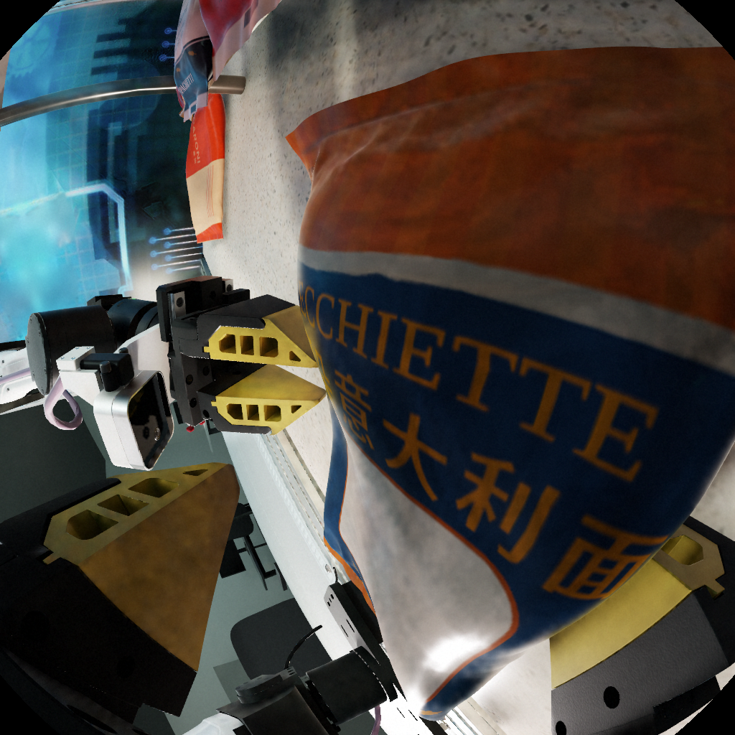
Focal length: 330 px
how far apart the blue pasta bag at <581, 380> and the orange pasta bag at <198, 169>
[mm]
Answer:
about 597 millimetres
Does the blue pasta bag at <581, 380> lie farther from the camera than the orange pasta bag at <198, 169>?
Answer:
no
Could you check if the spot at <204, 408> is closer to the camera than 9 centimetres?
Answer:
no
